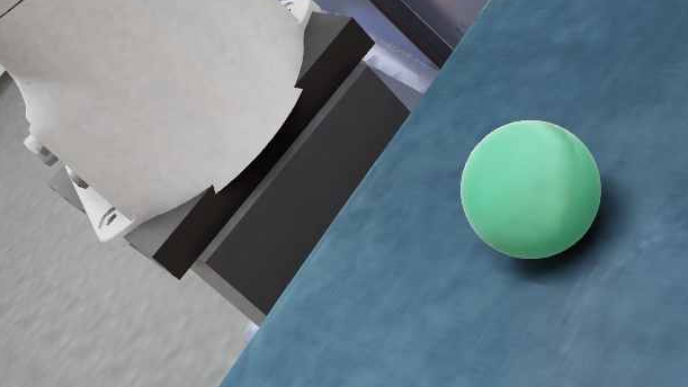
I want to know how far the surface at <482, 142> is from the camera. 43 cm
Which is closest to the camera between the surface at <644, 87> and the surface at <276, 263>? the surface at <644, 87>
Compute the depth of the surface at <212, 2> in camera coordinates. 63 cm
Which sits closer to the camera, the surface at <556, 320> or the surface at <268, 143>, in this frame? the surface at <556, 320>
